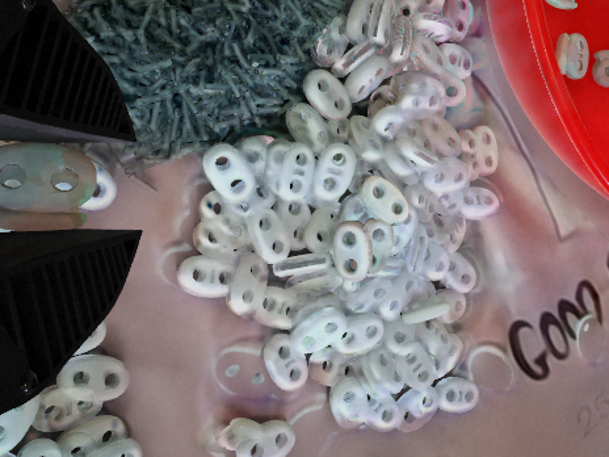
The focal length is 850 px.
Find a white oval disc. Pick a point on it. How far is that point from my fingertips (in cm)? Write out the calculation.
Where the fingertips would meet: pixel (78, 186), depth ≈ 18.2 cm
White oval disc: pixel (341, 264), depth ≈ 32.0 cm
Forward = object depth − fingertip depth = 32.0 − 18.2 = 13.8 cm
Right of the fingertips ≈ 4.4 cm
Down from the fingertips ≈ 3.7 cm
Distance = √(forward² + right² + down²) = √(13.8² + 4.4² + 3.7²) = 14.9 cm
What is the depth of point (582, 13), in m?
0.435
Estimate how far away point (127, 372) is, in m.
0.288
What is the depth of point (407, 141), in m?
0.336
